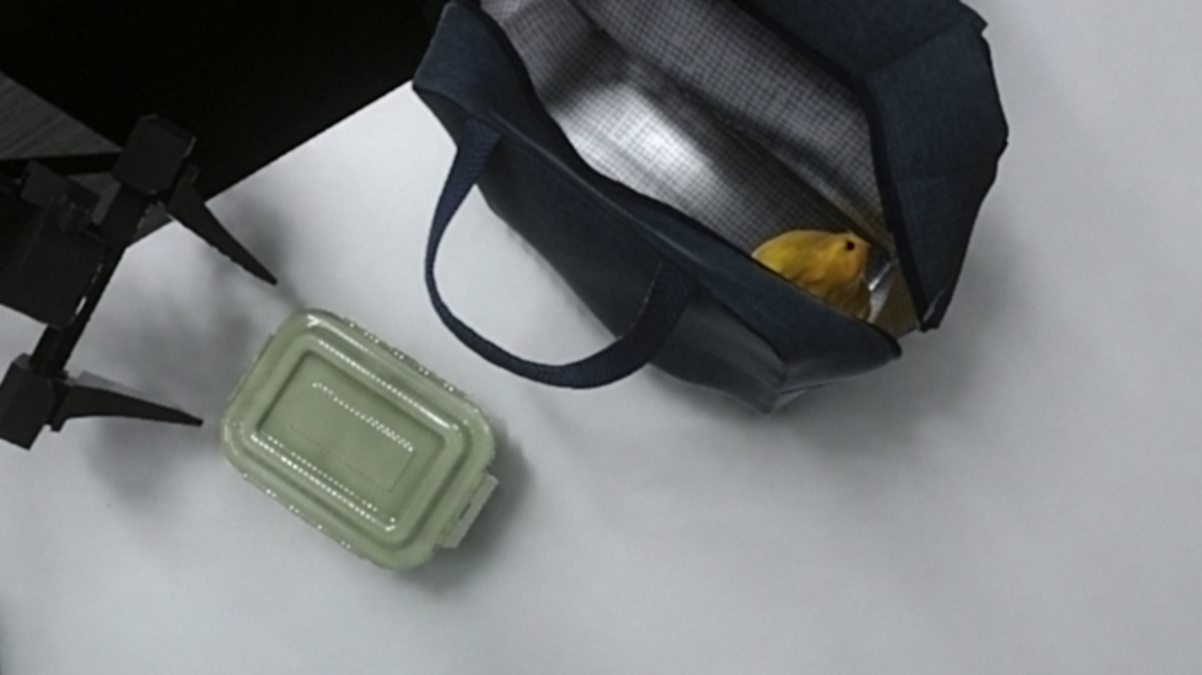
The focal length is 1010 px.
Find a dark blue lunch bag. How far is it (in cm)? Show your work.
Pixel: (777, 80)
Opposite edges: (414, 92), (997, 168)
Size in the image = sqrt((997 - 414)^2 + (168 - 92)^2) = 588 px
True size ≈ 25.3 cm
Distance = focal length * true size / size in the image = 1010 * 25.3 / 588 = 43.5 cm
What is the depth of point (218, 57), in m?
0.860
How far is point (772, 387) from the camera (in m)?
0.482
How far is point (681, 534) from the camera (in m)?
0.575
